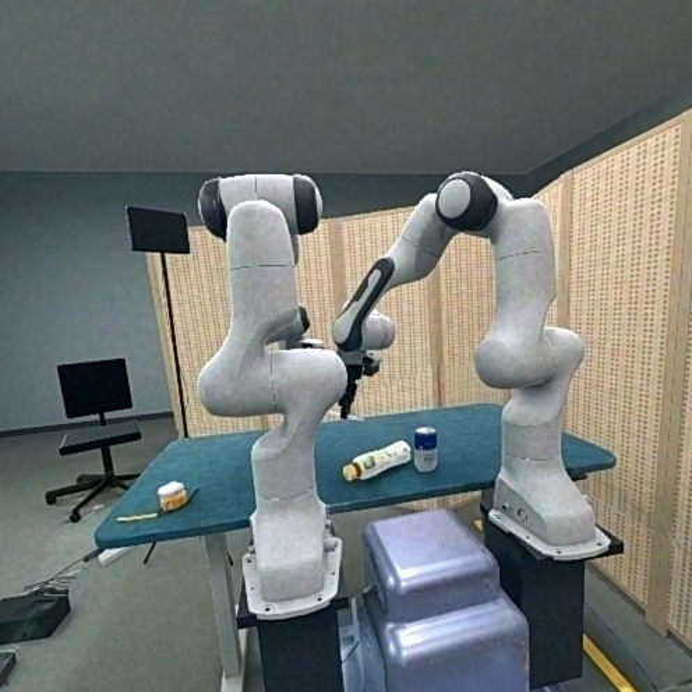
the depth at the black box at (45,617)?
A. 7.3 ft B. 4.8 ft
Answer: B. 4.8 ft
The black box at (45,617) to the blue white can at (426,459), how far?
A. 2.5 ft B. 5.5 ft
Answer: B. 5.5 ft
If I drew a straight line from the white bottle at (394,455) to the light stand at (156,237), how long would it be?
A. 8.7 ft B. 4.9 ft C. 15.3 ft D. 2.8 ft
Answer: B. 4.9 ft
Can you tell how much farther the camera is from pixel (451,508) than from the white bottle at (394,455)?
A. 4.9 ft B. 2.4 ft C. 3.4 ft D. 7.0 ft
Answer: C. 3.4 ft
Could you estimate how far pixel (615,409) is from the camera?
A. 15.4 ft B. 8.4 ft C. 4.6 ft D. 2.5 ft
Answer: C. 4.6 ft
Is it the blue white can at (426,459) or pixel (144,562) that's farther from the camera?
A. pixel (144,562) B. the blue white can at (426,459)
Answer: A. pixel (144,562)
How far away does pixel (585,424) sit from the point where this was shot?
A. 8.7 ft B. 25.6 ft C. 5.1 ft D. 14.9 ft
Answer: C. 5.1 ft
